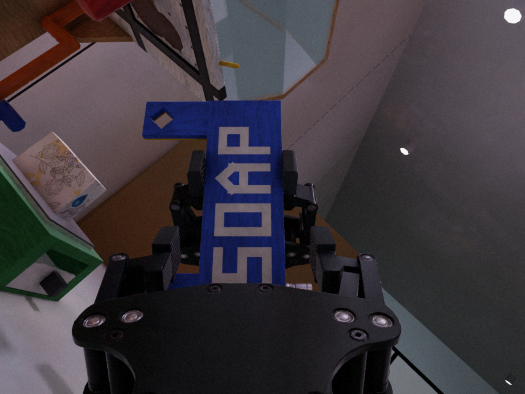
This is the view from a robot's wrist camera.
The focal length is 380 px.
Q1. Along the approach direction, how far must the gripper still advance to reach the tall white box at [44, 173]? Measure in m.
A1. 0.292m

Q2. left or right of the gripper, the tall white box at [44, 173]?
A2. Left

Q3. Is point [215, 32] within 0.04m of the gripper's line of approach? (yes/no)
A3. No

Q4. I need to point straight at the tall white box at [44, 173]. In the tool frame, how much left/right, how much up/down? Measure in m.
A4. 0.254m left / 0.051m down

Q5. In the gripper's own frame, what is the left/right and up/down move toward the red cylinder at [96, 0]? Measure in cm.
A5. 10.7cm left / 12.2cm up

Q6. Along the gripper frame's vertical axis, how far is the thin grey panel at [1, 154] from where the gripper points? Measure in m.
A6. 0.025m down

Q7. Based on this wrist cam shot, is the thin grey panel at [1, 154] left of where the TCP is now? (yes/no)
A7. Yes

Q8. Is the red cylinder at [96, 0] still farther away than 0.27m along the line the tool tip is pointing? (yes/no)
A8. No

